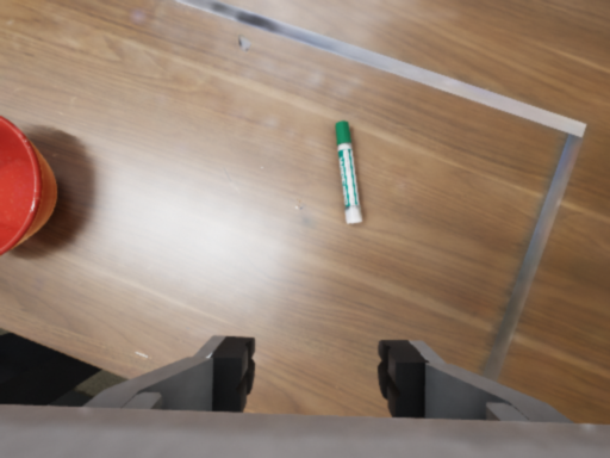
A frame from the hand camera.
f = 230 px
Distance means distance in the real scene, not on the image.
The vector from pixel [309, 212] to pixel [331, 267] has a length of 0.073 m.
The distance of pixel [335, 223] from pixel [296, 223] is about 0.048 m.
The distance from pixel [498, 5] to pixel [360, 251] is 0.349 m.
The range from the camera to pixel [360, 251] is 0.286 m.
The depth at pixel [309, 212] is 0.288 m.
